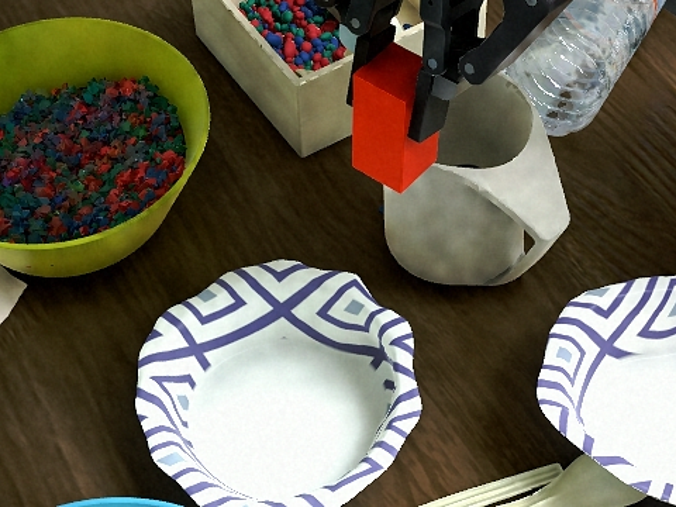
<question>Which object, the wooden box at [290, 93] or the red block at [378, 130], has more distance to the camera?</question>
<answer>the wooden box</answer>
<question>What is the direct line distance between the white patterned bowl at [278, 431] and the plastic spoon at [544, 476]?</question>
<answer>about 0.137 metres</answer>
<question>What depth would a depth sensor at the camera report for the white patterned bowl at [278, 431]?</question>
<answer>about 0.788 metres</answer>
<question>What's the z-distance of the plastic spoon at [544, 476] from the camera?</question>
<answer>about 0.763 metres</answer>
